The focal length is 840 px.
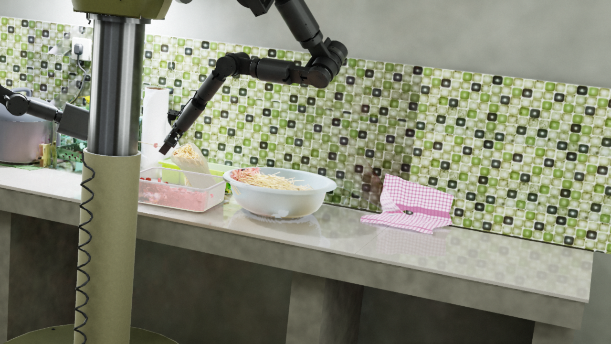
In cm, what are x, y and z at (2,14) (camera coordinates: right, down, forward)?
(-115.8, -60.2, 321.3)

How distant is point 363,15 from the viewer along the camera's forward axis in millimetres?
2734

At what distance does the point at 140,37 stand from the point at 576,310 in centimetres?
133.1

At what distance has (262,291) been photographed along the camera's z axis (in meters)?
2.967

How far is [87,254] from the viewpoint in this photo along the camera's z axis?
2282 millimetres

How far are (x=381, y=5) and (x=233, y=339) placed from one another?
1288 mm

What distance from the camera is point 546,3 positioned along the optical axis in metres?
2.538

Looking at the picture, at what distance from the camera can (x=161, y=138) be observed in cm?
294.4

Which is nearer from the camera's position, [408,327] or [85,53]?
[408,327]

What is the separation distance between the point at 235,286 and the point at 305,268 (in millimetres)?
719

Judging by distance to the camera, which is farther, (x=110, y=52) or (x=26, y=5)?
(x=26, y=5)

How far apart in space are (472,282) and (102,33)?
1166 mm

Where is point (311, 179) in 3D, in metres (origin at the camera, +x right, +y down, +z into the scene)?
(0.020, 0.024, 2.772)

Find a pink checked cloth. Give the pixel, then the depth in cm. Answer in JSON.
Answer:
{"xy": [428, 203], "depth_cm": 270.8}

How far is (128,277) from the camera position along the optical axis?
2.367 m

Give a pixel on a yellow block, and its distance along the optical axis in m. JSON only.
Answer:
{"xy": [46, 160], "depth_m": 2.956}

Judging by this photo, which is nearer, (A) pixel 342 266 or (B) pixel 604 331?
(A) pixel 342 266

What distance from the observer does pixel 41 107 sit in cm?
256.2

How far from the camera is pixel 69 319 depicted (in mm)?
3142
